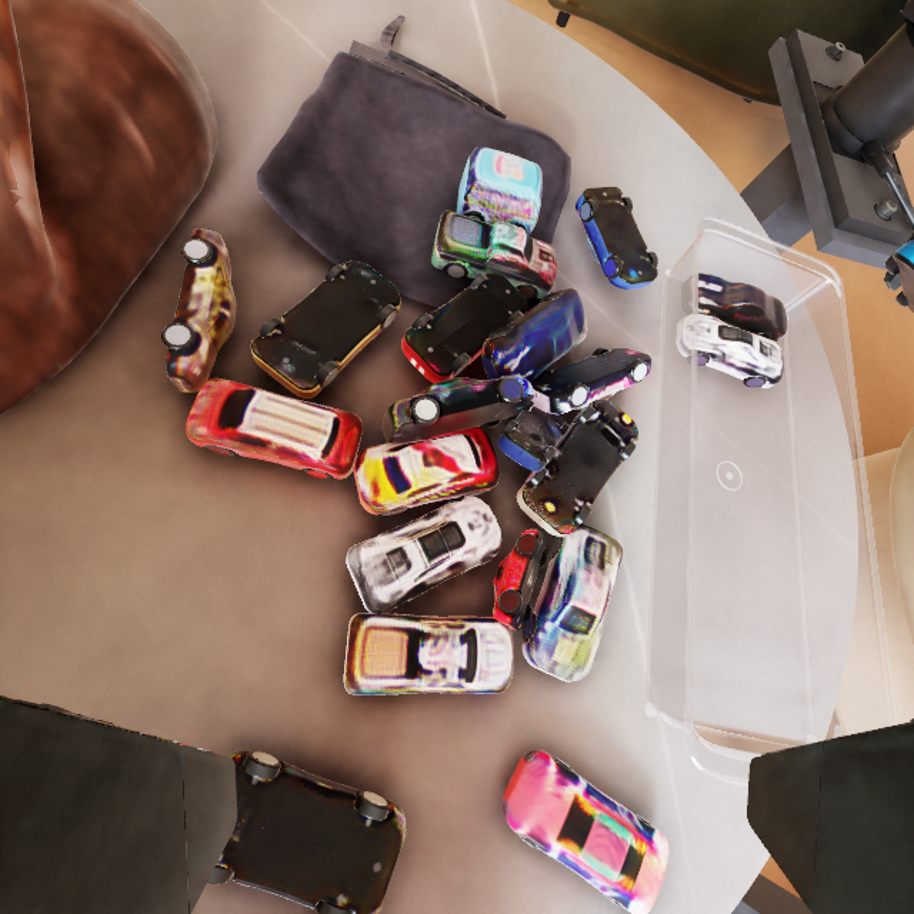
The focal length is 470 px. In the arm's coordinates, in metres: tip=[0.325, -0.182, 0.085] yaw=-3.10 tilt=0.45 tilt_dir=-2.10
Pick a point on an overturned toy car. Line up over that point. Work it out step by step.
Overturned toy car: at (446, 327)
Where the gripper would land: (402, 668)
Gap right in the image ≈ 0.015 m
Gap up in the image ≈ 0.145 m
Image right, in the arm's axes = (cos(yaw), sin(yaw)) = (cos(-3.10), sin(-3.10)) = (-0.999, -0.042)
Image up, in the arm's axes = (-sin(yaw), cos(yaw)) = (0.042, -0.999)
Move = gap right × image right + gap up × image up = 0.015 × (-0.999, -0.042) + 0.145 × (0.042, -0.999) = (-0.009, -0.145) m
Goal = tip + move = (0.325, -0.182) + (-0.009, -0.145) = (0.316, -0.327) m
Distance to move = √((-0.009)² + (-0.145)²) = 0.145 m
Lined up to begin with (within 0.02 m)? 0.145 ≥ 0.02, so no
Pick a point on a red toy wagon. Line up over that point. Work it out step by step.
Red toy wagon: at (276, 419)
Where the gripper would land: (402, 668)
Gap right in the image ≈ -0.053 m
Gap up in the image ≈ 0.090 m
Image right, in the arm's axes = (cos(yaw), sin(yaw)) = (cos(-3.10), sin(-3.10)) = (-0.999, -0.042)
Image up, in the arm's axes = (-sin(yaw), cos(yaw)) = (0.042, -0.999)
Move = gap right × image right + gap up × image up = -0.053 × (-0.999, -0.042) + 0.090 × (0.042, -0.999) = (0.057, -0.088) m
Goal = tip + move = (0.325, -0.182) + (0.057, -0.088) = (0.382, -0.270) m
Distance to move = √(0.057² + (-0.088)²) = 0.105 m
Lined up to begin with (within 0.02 m)? 0.105 ≥ 0.02, so no
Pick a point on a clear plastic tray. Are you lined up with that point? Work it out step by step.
Clear plastic tray: at (757, 673)
Where the gripper would land: (402, 668)
Gap right in the image ≈ 0.175 m
Gap up in the image ≈ -0.009 m
Image right, in the arm's axes = (cos(yaw), sin(yaw)) = (cos(-3.10), sin(-3.10)) = (-0.999, -0.042)
Image up, in the arm's axes = (-sin(yaw), cos(yaw)) = (0.042, -0.999)
Move = gap right × image right + gap up × image up = 0.175 × (-0.999, -0.042) + (-0.009) × (0.042, -0.999) = (-0.175, 0.002) m
Goal = tip + move = (0.325, -0.182) + (-0.175, 0.002) = (0.150, -0.180) m
Distance to move = √((-0.175)² + 0.002²) = 0.175 m
Lined up (within 0.02 m)? 0.175 ≥ 0.02, so no
